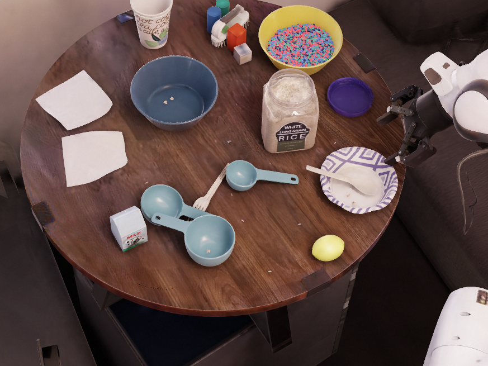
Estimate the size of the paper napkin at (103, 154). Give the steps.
Real span: about 12.2 cm
Edges: (63, 161), (125, 151)
Span in pixels = sqrt((125 - 63)^2 + (161 - 151)^2) = 63 px
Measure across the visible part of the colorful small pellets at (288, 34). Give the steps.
Real span: about 5.2 cm
Edges: (277, 38), (300, 31)
Span in pixels = sqrt((300 - 277)^2 + (38 - 31)^2) = 24 px
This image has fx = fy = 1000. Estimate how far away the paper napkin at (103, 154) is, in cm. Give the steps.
Depth = focal length * real span / span in pixels = 1000 * 12.2 / 63 = 193.7 cm
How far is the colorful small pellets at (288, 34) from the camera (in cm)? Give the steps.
Depth = focal length * real span / span in pixels = 1000 * 5.2 / 24 = 216.7 cm
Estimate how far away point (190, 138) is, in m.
2.010
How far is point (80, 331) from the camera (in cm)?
248.0
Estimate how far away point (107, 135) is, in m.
2.008
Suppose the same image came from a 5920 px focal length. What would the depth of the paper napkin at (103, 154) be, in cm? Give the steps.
Depth = focal length * real span / span in pixels = 5920 * 12.2 / 63 = 1146.4 cm
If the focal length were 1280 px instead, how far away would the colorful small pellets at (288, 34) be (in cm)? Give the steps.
Depth = focal length * real span / span in pixels = 1280 * 5.2 / 24 = 277.3 cm
